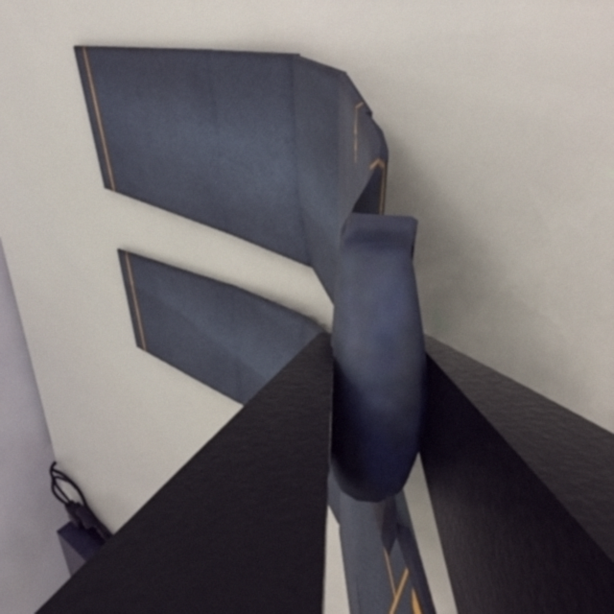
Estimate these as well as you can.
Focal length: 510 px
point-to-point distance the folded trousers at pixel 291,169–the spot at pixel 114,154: 20.6 cm
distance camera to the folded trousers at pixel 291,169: 32.9 cm
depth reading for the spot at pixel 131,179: 45.2 cm
